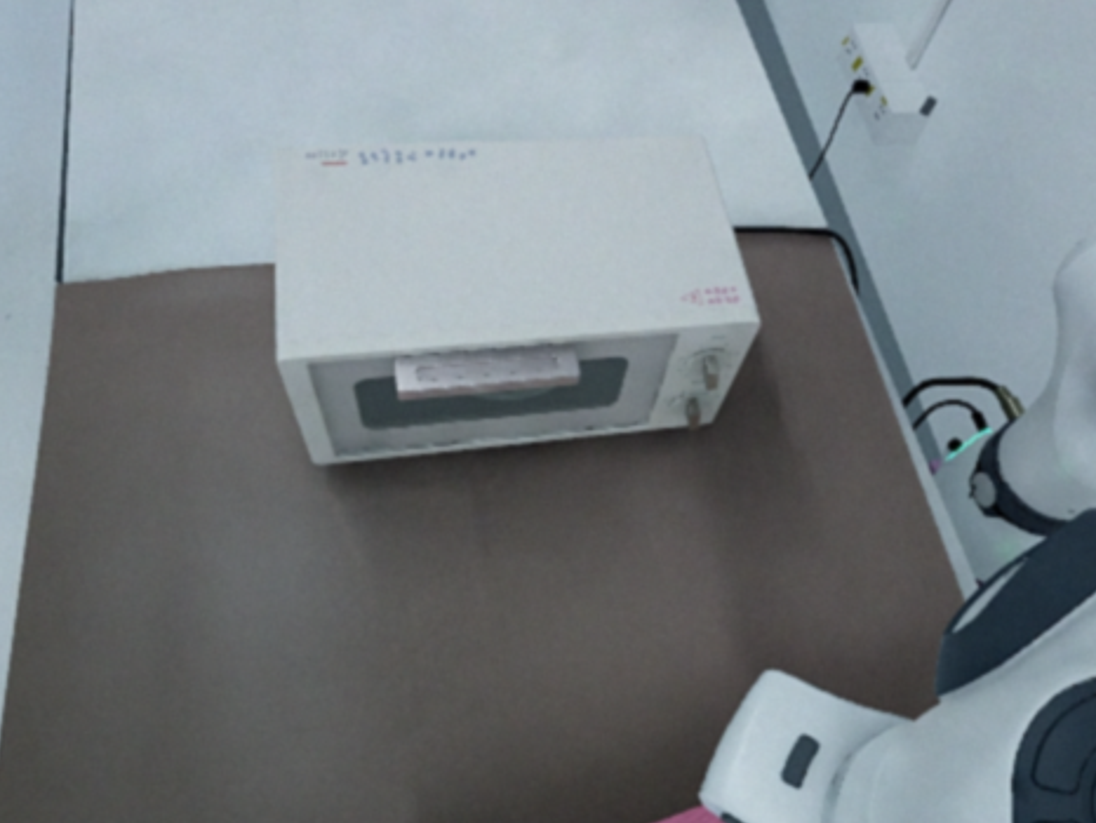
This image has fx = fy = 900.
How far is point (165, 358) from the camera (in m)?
0.833
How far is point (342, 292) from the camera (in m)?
0.662
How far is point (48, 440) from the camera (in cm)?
77.7
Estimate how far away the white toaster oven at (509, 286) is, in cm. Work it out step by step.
Physical span: about 35.7 cm
Endpoints: (275, 308), (742, 266)
Apparent span = sqrt((742 - 275)^2 + (308 - 266)^2) = 469 px
Depth = focal length * physical span / apparent span = 900 * 35.7 / 469 = 68.5 cm
